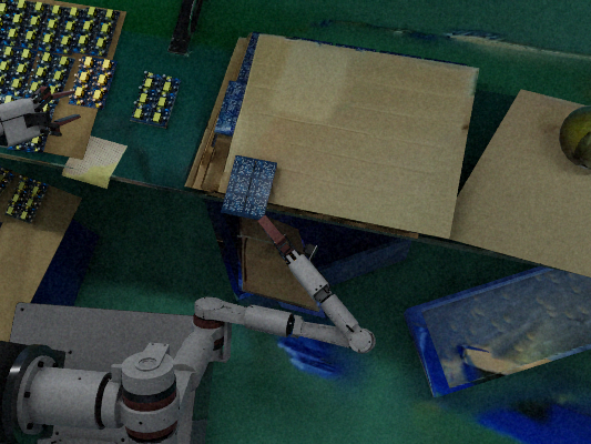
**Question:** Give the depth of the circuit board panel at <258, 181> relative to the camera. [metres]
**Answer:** 1.47 metres

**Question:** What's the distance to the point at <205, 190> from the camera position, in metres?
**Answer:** 1.55 metres

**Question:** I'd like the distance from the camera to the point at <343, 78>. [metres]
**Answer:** 1.54 metres

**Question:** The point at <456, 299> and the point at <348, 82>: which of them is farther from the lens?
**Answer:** The point at <456, 299>

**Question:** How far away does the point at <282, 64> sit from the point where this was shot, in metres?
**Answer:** 1.56 metres

